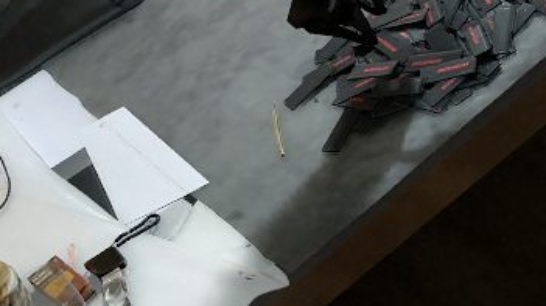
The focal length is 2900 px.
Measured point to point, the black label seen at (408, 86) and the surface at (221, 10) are 0.36 metres apart.
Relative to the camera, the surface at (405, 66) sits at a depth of 3.17 metres.
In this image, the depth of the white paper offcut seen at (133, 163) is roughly 3.28 metres.
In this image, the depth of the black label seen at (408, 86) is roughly 3.13 metres.
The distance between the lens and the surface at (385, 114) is 3.13 metres.
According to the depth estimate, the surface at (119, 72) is 3.42 metres from the camera.
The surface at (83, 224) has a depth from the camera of 3.20 metres.
